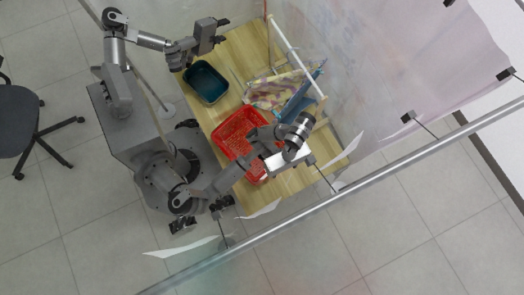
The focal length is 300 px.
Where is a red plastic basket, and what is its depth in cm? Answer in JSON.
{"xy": [258, 118], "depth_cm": 154.4}
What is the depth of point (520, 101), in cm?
54.1
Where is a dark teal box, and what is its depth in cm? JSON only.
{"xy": [198, 81], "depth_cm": 168.9}
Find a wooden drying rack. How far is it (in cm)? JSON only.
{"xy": [269, 18], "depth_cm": 127.3}
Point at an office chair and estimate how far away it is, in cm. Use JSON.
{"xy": [19, 114], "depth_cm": 191.0}
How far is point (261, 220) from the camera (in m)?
2.22
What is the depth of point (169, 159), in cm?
113.8
